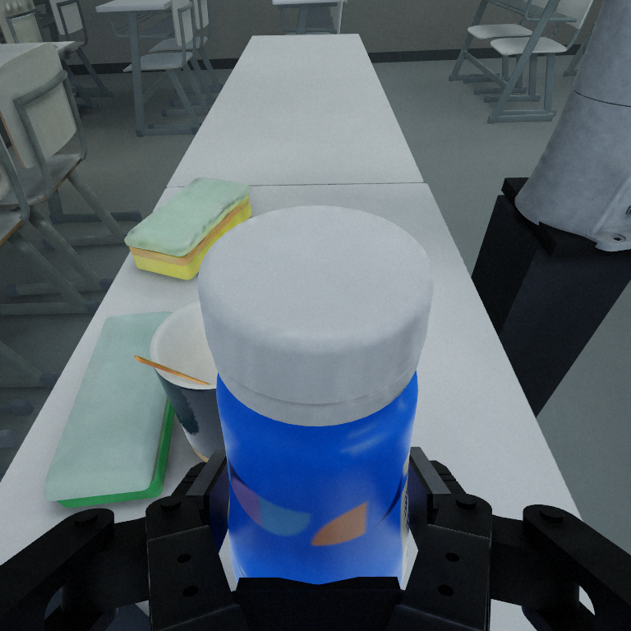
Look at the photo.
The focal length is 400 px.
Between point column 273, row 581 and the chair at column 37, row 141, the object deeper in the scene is the chair at column 37, row 141.
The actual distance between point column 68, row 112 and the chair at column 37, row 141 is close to 11 inches.
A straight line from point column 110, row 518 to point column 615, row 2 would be 22 inches long.
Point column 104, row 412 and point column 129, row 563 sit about 9 inches from each other.
